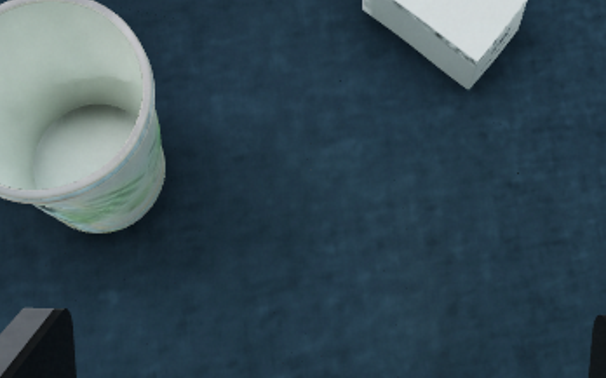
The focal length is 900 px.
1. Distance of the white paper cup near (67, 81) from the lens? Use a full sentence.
The distance from the camera to the white paper cup near (67, 81) is 35.0 cm.
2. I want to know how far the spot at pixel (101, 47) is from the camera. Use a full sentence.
Measured from the camera, the spot at pixel (101, 47) is 32.4 cm away.
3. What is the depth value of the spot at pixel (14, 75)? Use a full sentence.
From the viewpoint of this photo, the spot at pixel (14, 75) is 32.9 cm away.
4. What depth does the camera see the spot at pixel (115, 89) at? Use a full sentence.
The distance from the camera to the spot at pixel (115, 89) is 35.4 cm.
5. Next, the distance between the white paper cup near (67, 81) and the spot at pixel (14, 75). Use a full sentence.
The spot at pixel (14, 75) lies at a distance from the white paper cup near (67, 81) of about 2.5 cm.
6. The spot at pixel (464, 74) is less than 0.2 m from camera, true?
no
